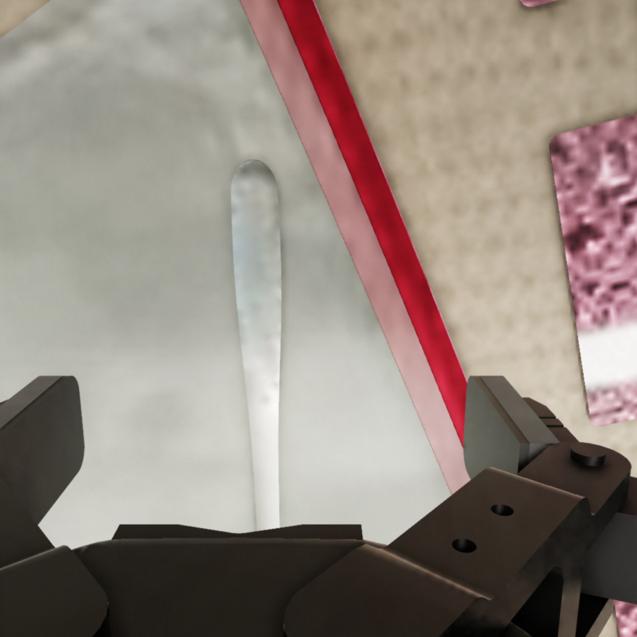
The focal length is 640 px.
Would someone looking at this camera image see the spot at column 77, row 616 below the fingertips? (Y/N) Y.
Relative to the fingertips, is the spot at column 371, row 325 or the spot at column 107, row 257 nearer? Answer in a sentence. It would be the spot at column 371, row 325.
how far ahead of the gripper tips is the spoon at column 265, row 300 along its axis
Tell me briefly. Roughly 0.036 m ahead of the tips.
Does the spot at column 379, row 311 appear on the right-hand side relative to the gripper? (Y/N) Y
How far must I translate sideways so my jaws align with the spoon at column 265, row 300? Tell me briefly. 0.005 m to the left, roughly.
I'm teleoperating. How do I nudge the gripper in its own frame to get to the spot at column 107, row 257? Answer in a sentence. Move the gripper 0.049 m to the left, 0.029 m up and 0.038 m forward.
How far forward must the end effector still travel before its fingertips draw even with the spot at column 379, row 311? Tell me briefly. The spot at column 379, row 311: 0.038 m.
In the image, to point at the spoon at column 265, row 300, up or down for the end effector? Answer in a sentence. Shift up.
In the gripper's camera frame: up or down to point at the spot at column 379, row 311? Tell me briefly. Up, in the image.
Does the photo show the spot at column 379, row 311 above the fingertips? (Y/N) Y.
